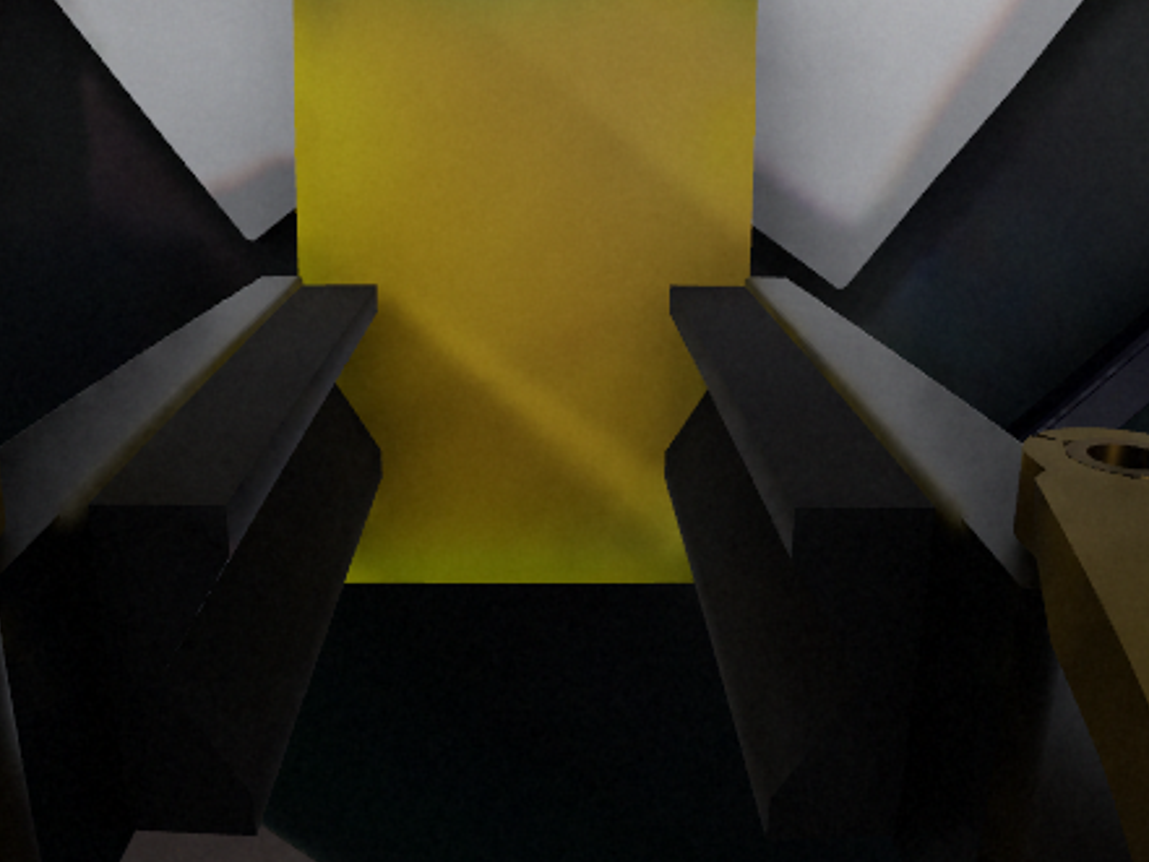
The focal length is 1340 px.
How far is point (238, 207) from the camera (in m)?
0.164
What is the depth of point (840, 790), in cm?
7.2
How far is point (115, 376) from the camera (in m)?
0.091
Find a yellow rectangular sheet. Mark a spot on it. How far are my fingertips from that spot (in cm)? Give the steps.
Where the fingertips would meet: at (523, 383), depth ≈ 13.3 cm
Yellow rectangular sheet: at (475, 363), depth ≈ 13.4 cm
Ahead = object depth - fingertip depth = 13.4 - 13.3 = 0.1 cm
Right of the fingertips ≈ -0.5 cm
Down from the fingertips ≈ -0.2 cm
Total distance = √(ahead² + right² + down²) = √(0.1² + (-0.5)² + (-0.2)²) = 0.5 cm
